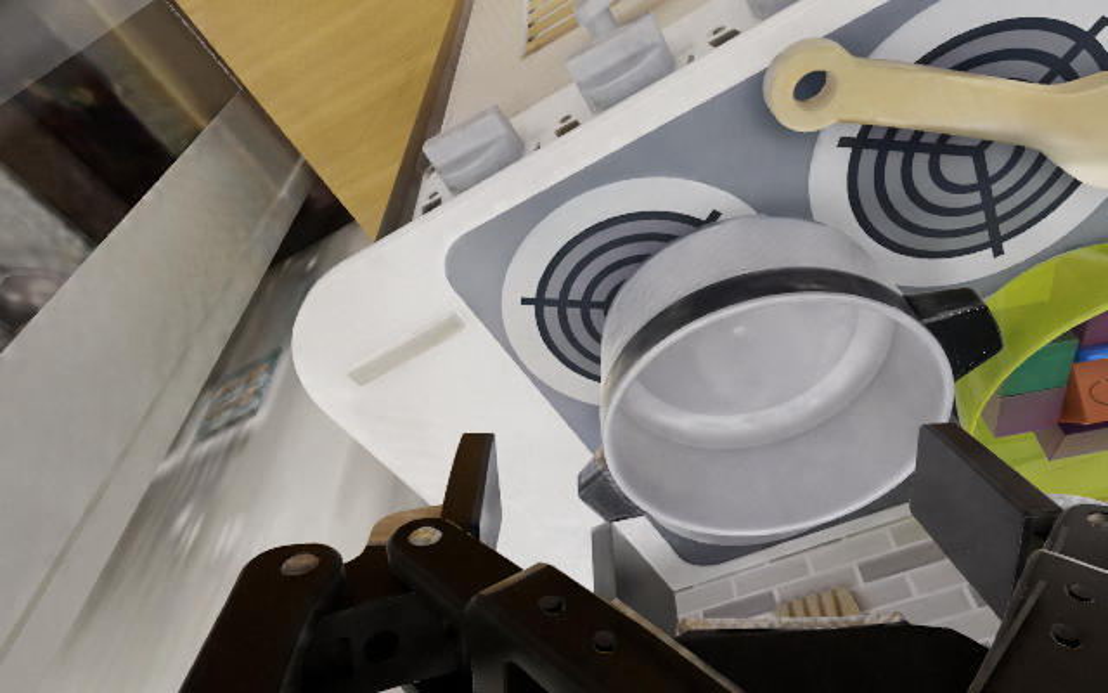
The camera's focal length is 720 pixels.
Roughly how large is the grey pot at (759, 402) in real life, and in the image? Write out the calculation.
True size ≈ 12.7 cm
Edges: (601, 351), (950, 412)
Size in the image = √((950 - 601)² + (412 - 351)²) = 354 px
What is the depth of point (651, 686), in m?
0.073
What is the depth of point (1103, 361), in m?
0.285
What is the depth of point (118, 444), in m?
0.584
